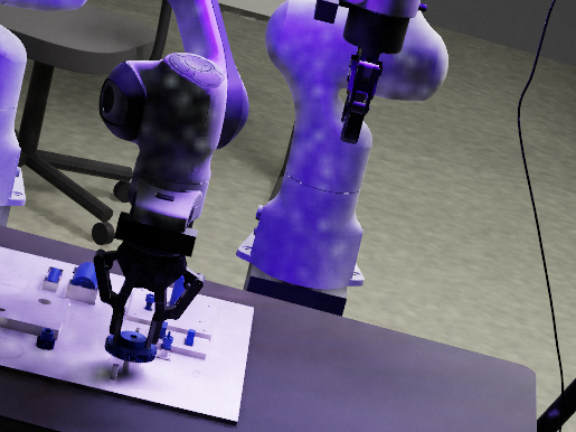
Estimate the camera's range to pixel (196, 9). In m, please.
Approx. 2.52 meters.
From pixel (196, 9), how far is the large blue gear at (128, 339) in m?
Approx. 0.41 meters.
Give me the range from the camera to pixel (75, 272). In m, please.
Approx. 2.70 meters.
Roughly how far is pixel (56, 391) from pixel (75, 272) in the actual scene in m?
Approx. 0.31 meters.
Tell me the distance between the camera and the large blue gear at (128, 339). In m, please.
Approx. 2.47 meters.
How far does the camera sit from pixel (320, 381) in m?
Approx. 2.63 meters.
